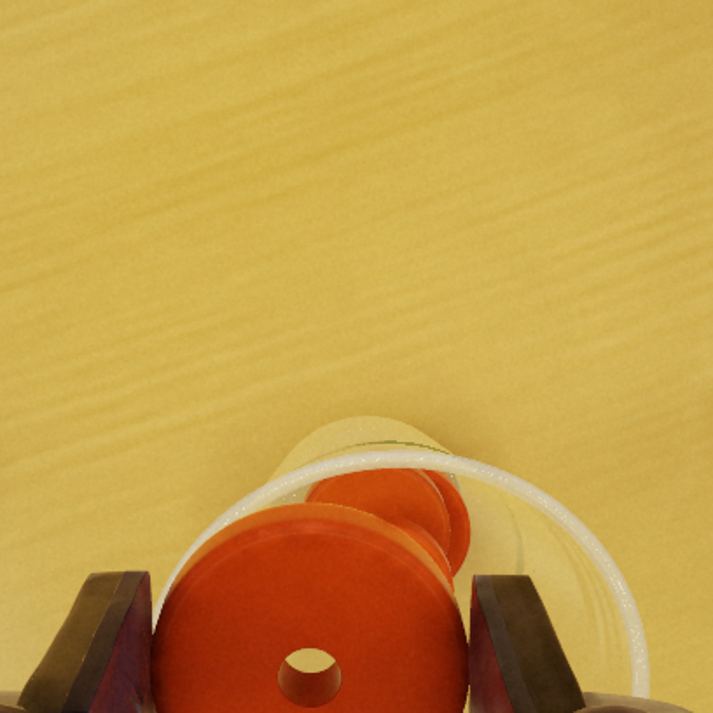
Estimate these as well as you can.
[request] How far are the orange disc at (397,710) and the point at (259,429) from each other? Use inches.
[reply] It's about 7.4 inches.
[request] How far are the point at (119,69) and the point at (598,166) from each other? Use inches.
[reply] It's about 5.0 inches.
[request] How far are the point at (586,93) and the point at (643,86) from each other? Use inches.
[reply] It's about 0.6 inches.
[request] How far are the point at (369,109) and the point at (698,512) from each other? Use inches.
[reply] It's about 5.6 inches.
